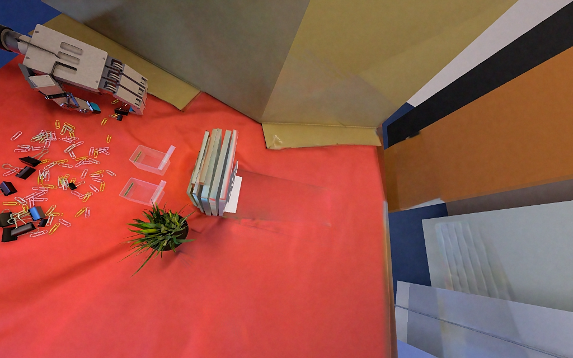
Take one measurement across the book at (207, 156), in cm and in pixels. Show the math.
True span ≈ 14.2 cm
Edge pixels: (200, 186), (214, 128)
Span in the image = sqrt((214 - 200)^2 + (186 - 128)^2) = 60 px
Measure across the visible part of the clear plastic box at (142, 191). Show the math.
True span ≈ 6.0 cm
Edge pixels: (139, 203), (145, 181)
Span in the image = sqrt((145 - 139)^2 + (203 - 181)^2) = 23 px
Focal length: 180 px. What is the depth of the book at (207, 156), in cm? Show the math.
Distance from the camera = focal length * true span / span in the image = 180 * 14.2 / 60 = 42.6 cm
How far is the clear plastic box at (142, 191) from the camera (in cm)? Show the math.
Distance from the camera = focal length * true span / span in the image = 180 * 6.0 / 23 = 47.0 cm
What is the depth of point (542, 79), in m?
0.694
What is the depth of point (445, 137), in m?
0.962
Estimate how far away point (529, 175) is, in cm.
64.8
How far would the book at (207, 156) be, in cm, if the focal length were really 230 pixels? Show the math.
Distance from the camera = focal length * true span / span in the image = 230 * 14.2 / 60 = 54.4 cm
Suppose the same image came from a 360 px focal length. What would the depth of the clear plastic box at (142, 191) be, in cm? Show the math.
Distance from the camera = focal length * true span / span in the image = 360 * 6.0 / 23 = 93.9 cm
